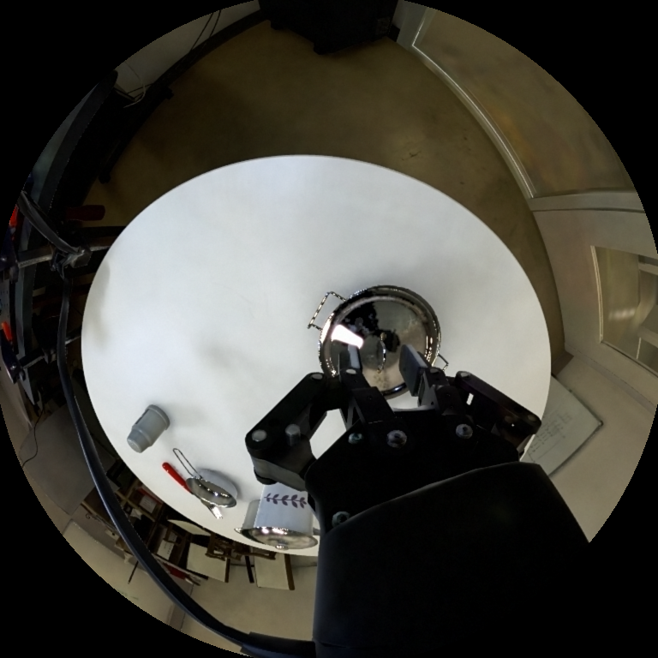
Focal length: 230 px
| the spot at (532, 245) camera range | 0.827 m. |
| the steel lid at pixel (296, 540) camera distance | 0.205 m. |
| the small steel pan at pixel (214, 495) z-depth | 0.332 m. |
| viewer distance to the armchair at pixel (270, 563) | 1.030 m. |
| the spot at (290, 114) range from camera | 0.678 m. |
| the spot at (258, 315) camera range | 0.216 m. |
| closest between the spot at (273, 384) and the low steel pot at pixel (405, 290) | The low steel pot at pixel (405, 290). |
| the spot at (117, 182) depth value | 0.727 m. |
